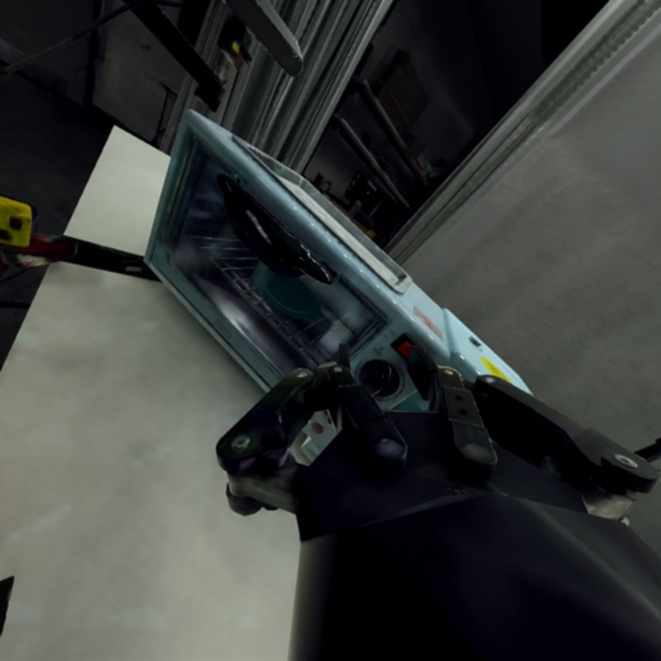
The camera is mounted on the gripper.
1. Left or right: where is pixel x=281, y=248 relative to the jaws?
Left
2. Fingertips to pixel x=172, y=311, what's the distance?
Approximately 27.2 centimetres
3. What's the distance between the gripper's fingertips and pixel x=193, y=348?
Approximately 22.7 centimetres
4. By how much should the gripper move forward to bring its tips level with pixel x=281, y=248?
Approximately 2.2 centimetres
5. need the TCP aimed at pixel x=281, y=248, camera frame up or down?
Up
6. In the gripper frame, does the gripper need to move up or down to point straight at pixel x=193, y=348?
Down
